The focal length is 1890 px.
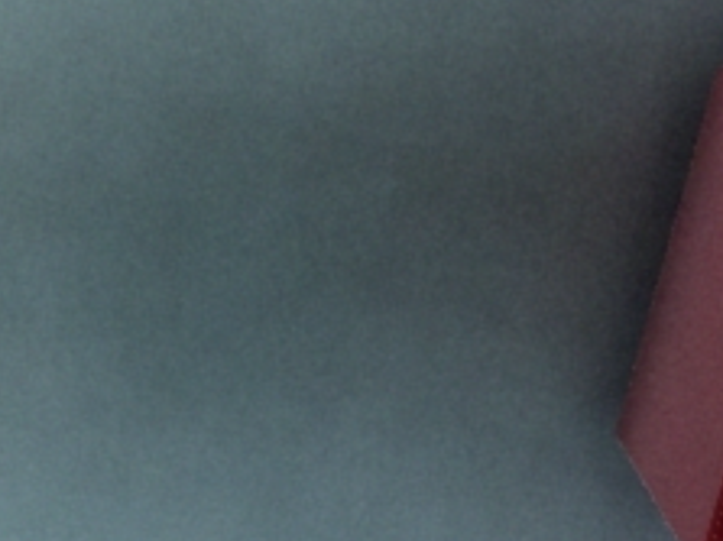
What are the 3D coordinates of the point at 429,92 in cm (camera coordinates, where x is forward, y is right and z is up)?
(19.1, 0.7, 1.8)

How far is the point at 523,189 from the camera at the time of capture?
194mm

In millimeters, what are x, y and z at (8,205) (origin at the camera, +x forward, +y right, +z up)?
(192, -36, 7)

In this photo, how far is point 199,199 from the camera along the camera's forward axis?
0.632ft

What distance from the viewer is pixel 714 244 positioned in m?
0.178

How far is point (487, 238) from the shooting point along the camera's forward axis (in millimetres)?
195

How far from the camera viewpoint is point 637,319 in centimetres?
19.7

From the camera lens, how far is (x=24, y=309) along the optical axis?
7.64 inches

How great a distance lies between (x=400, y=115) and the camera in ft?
0.629

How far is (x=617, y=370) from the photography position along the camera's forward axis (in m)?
0.198

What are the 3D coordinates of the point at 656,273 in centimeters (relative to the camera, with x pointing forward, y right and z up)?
(19.6, 3.0, 0.0)

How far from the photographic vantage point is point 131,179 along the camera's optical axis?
19.2 cm
